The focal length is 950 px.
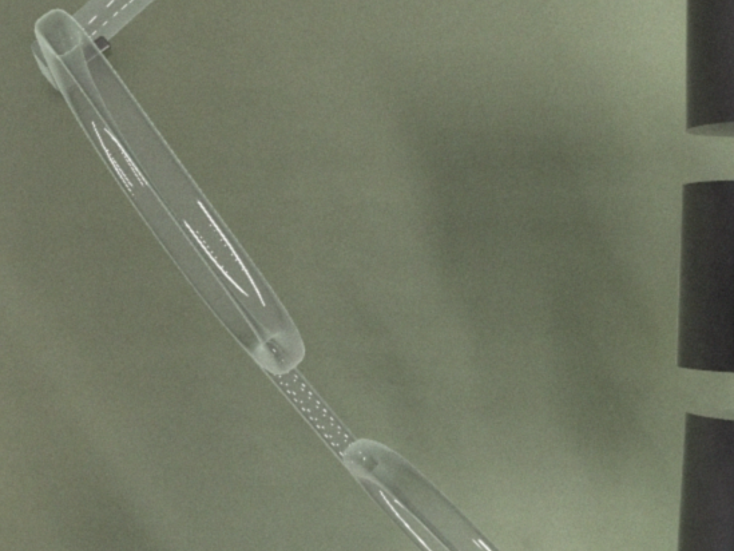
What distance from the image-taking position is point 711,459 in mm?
123

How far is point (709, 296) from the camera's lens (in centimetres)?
12.0

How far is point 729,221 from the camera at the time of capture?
0.389 ft

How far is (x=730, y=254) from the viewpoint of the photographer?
118mm

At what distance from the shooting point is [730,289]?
0.388ft

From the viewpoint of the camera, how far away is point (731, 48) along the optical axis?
11.2cm

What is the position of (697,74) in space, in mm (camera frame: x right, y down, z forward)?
(40, -24, 116)

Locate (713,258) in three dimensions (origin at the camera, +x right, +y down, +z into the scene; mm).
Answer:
(44, -2, 120)

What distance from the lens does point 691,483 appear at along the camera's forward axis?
0.125 metres

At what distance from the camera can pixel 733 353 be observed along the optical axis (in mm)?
118

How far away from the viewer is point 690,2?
4.63 inches
